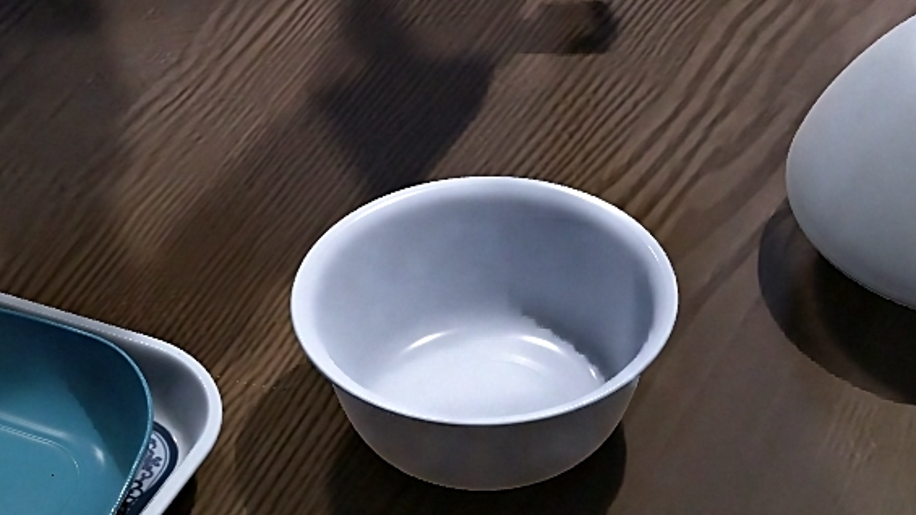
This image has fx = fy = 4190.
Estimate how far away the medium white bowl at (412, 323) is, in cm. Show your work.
Actual size ≈ 11.3 cm
Edges: (347, 416), (637, 223)
Apparent size = √((637 - 347)² + (416 - 223)²) = 348 px
Distance = focal length × actual size / apparent size = 4190 × 11.3 / 348 = 136.1 cm
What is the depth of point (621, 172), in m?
1.42
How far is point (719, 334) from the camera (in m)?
1.35
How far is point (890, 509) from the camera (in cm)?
128.5
